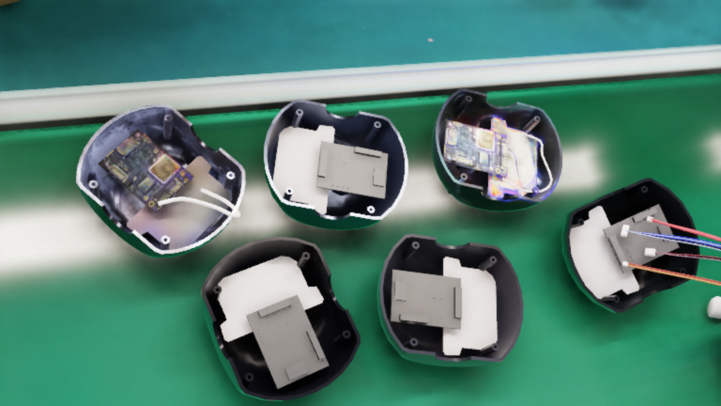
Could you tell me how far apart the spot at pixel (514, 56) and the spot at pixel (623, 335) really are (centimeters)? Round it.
27 centimetres
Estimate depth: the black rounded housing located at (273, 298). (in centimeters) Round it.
53 centimetres
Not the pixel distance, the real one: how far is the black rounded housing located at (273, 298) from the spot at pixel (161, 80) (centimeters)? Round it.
20 centimetres
